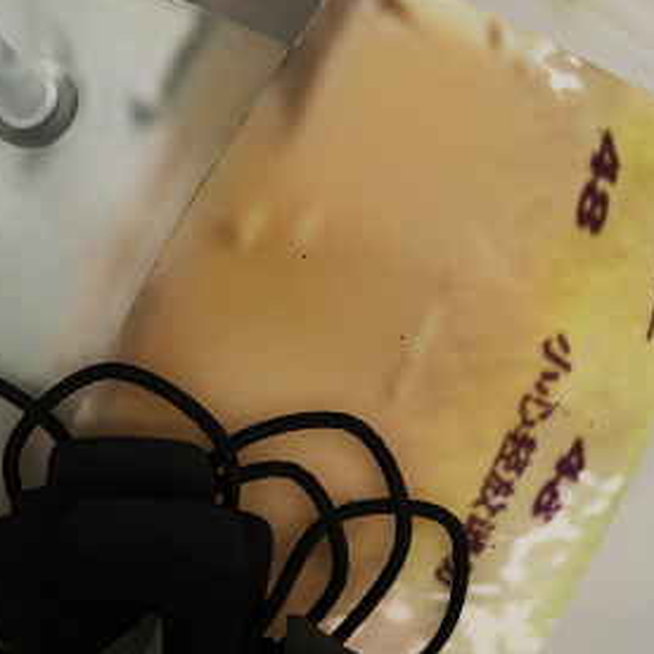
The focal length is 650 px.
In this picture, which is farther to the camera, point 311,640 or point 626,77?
point 626,77

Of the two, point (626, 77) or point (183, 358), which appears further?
point (626, 77)

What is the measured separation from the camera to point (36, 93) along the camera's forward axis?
0.16 metres

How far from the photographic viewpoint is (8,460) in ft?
0.57

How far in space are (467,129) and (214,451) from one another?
0.12 m

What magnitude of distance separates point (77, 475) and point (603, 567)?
193mm

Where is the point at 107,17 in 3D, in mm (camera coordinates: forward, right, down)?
(183, -70, -99)

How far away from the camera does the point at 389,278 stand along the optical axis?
0.642 feet

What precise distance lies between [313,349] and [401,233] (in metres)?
0.04

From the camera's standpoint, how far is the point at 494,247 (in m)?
0.20

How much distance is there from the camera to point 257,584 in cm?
18.5

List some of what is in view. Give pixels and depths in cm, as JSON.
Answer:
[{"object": "cardboard strip", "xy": [392, 285], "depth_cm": 19.6}]

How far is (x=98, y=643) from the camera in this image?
14.8cm

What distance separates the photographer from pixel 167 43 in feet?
0.61

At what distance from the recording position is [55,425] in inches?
6.83

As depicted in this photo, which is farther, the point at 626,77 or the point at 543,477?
the point at 626,77

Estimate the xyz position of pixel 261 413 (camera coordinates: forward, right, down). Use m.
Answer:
(0.192, -0.019, 0.026)

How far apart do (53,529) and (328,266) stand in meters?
0.11
